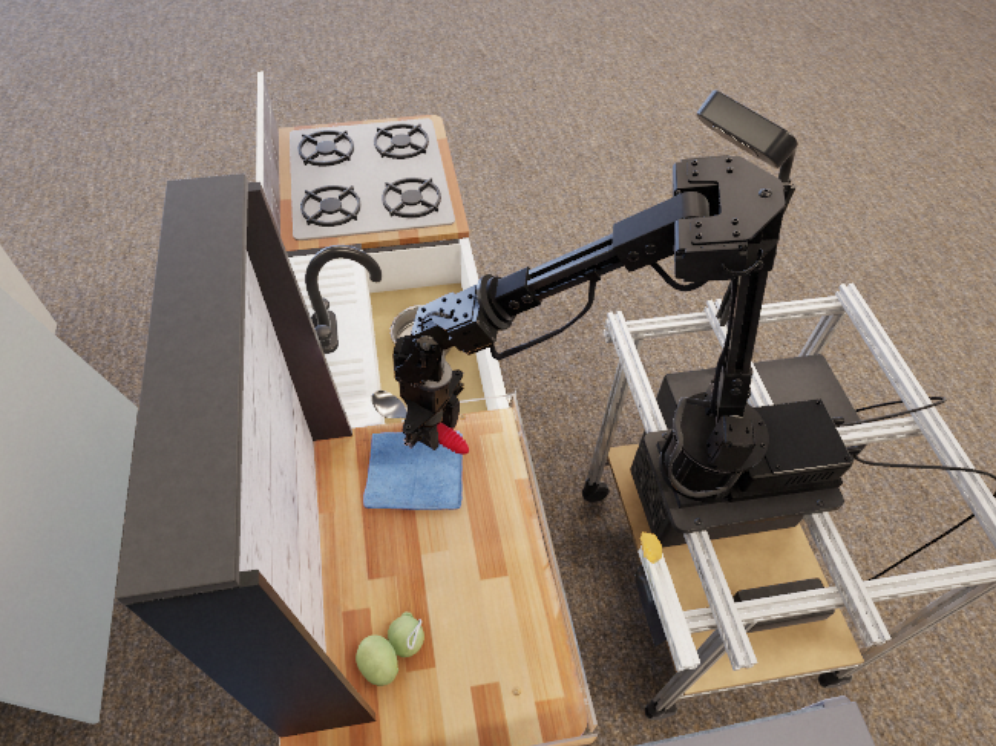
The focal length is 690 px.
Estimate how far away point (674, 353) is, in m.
1.613
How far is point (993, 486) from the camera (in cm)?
142.3
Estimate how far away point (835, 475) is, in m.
0.770
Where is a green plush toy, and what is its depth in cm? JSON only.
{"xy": [406, 641], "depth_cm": 67.2}
